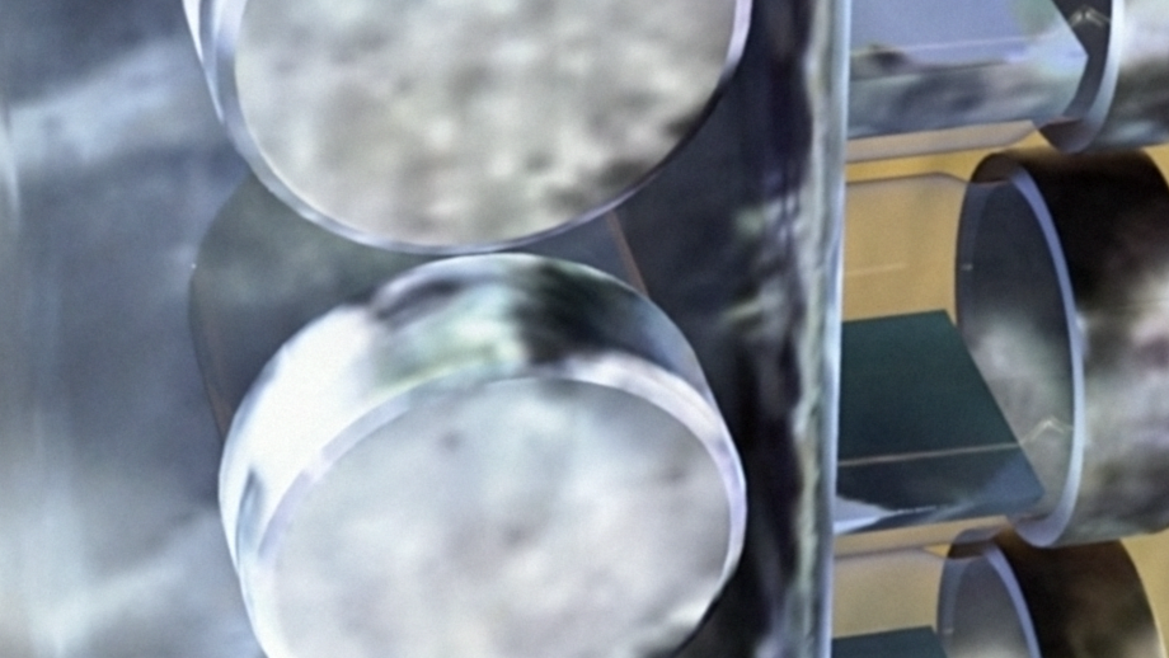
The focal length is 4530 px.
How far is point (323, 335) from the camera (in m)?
0.405
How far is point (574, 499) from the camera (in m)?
0.406
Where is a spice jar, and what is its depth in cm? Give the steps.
Location: (409, 419)
Edge pixels: (220, 484), (714, 399)
Span in pixels = sqrt((714 - 220)**2 + (484 - 399)**2) = 501 px
True span ~ 4.5 cm
Distance = focal length * true span / span in pixels = 4530 * 4.5 / 501 = 40.7 cm
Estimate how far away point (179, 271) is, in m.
0.435
